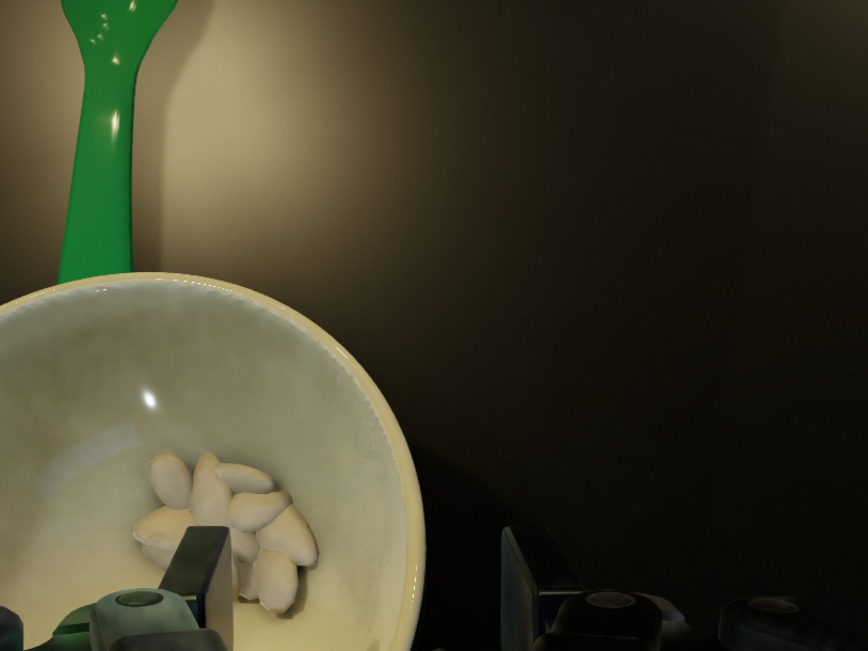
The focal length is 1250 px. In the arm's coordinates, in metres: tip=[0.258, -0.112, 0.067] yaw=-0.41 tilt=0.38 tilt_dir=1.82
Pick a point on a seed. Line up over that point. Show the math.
Seed: at (292, 524)
Going straight down, the gripper lands at: (389, 592)
Error right in the image ≈ -0.024 m
Error up in the image ≈ 0.013 m
Image right, in the arm's axes = (cos(yaw), sin(yaw)) = (cos(-0.41), sin(-0.41)) = (0.917, -0.399)
Image up, in the arm's axes = (-sin(yaw), cos(yaw)) = (0.399, 0.917)
Move = error right * image right + error up * image up = -0.024 * (0.917, -0.399) + 0.013 * (0.399, 0.917) = (-0.017, 0.021) m
New position = tip + move = (0.258, -0.112) + (-0.017, 0.021) = (0.241, -0.091) m
Length of the move = sqrt((-0.017)^2 + 0.021^2) = 0.027 m
Lined up before moving (within 0.02 m)? 0.027 >= 0.02, so no
